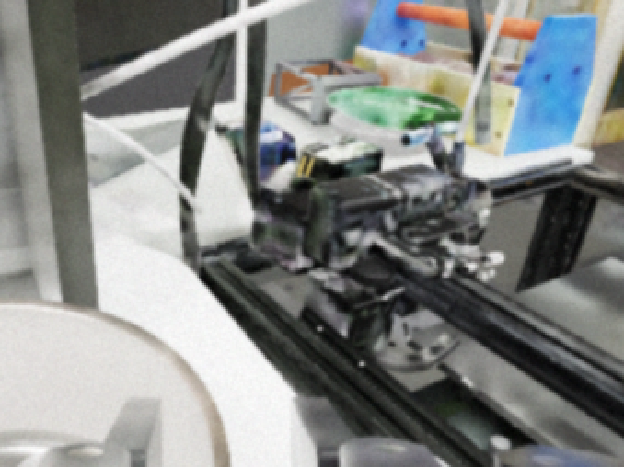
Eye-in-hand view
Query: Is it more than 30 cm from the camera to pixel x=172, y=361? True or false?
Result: false
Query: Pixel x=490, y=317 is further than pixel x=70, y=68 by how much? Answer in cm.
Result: 13.4
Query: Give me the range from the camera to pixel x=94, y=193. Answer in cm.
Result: 46.7
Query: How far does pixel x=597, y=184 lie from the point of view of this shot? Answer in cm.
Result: 59.5
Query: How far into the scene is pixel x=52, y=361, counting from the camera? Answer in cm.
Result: 16.0
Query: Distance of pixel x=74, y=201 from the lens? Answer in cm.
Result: 17.9
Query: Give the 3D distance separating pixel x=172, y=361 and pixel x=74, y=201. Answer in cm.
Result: 7.1
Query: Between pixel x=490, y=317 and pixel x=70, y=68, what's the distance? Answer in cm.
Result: 22.1
